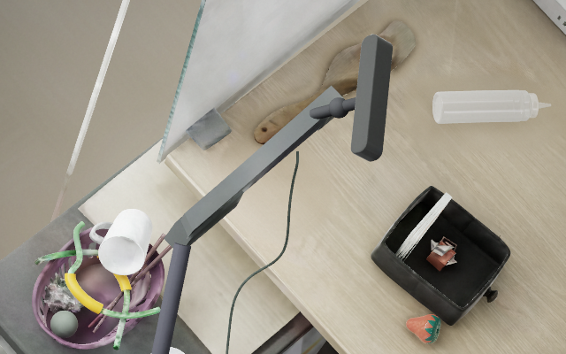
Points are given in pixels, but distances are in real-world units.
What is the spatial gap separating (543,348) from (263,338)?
1.440 feet

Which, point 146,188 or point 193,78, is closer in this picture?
point 193,78

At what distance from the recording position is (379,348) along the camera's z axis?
3.329 meters

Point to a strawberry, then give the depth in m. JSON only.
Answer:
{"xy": [419, 327], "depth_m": 3.320}

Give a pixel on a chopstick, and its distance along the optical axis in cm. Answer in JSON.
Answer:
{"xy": [140, 275], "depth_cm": 338.6}

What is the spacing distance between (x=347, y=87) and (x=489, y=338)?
0.456m

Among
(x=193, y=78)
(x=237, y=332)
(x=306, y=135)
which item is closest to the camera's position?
(x=306, y=135)

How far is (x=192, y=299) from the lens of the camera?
3.474 metres

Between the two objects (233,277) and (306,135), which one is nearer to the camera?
(306,135)

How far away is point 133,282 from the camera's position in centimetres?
338.6

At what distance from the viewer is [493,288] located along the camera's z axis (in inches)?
134.20

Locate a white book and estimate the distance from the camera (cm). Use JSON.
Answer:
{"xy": [416, 234], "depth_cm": 330.9}

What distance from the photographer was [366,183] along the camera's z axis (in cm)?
343.2

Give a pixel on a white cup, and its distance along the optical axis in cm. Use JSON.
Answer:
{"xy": [131, 242], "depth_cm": 339.9}

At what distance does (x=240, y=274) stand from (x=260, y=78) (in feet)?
1.026

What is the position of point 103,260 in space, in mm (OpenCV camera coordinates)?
(-271, 126, 3334)

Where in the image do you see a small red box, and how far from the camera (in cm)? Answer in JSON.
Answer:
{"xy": [441, 257], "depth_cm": 336.9}

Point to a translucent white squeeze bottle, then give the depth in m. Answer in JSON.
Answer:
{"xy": [442, 107], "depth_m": 3.458}

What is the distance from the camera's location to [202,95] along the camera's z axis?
3.318 metres

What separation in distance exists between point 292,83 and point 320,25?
0.409ft

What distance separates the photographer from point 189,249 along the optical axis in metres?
2.897

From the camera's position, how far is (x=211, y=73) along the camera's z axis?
326.6 centimetres

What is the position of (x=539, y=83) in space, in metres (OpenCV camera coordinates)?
(0.415, -0.151, 3.570)
